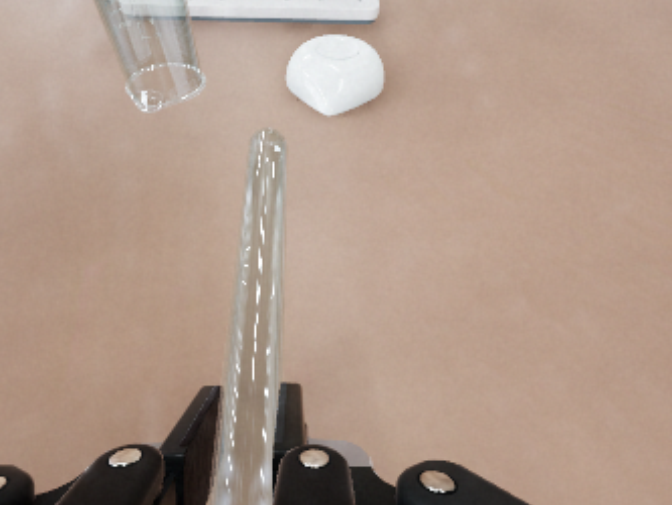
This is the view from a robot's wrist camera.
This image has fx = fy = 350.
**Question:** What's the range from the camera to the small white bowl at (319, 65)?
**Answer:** 22.3 centimetres

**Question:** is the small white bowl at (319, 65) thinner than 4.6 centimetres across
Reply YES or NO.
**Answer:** NO

